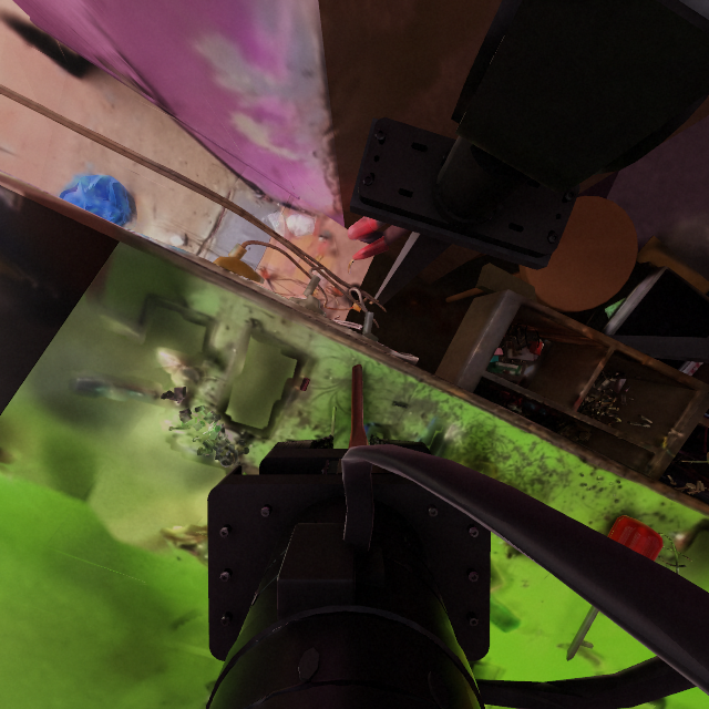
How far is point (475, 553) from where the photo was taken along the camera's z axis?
7.5 cm

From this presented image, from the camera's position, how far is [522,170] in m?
0.11

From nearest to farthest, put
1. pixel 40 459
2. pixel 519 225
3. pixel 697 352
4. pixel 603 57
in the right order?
pixel 603 57
pixel 519 225
pixel 40 459
pixel 697 352

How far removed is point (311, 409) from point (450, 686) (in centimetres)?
21.2

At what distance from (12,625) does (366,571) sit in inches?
24.02

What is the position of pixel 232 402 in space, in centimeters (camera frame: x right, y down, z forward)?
(-14.1, 5.5, 23.8)

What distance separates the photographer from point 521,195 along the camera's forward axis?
194 millimetres

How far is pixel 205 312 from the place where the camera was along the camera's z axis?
0.740 ft

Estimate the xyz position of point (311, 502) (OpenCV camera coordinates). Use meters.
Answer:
(-0.015, 0.053, 0.074)

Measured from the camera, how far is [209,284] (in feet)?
0.73

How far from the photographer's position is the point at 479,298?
393mm

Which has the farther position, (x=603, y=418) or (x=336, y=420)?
(x=603, y=418)

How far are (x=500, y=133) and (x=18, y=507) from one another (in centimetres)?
59.2

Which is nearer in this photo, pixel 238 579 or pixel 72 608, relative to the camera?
pixel 238 579

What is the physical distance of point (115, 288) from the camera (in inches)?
8.79

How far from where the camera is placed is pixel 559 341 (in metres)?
0.40

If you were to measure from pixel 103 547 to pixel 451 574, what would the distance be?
1.426 ft
